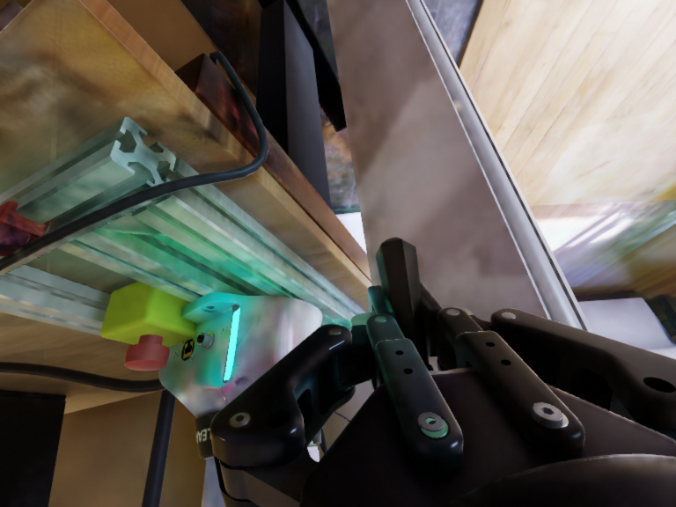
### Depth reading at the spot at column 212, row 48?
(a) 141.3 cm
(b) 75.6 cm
b

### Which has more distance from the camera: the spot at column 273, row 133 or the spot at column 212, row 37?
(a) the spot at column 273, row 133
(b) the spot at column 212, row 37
b

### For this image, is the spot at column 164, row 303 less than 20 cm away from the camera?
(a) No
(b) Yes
a

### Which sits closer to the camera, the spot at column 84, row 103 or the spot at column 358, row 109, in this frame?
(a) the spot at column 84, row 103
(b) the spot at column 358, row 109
a

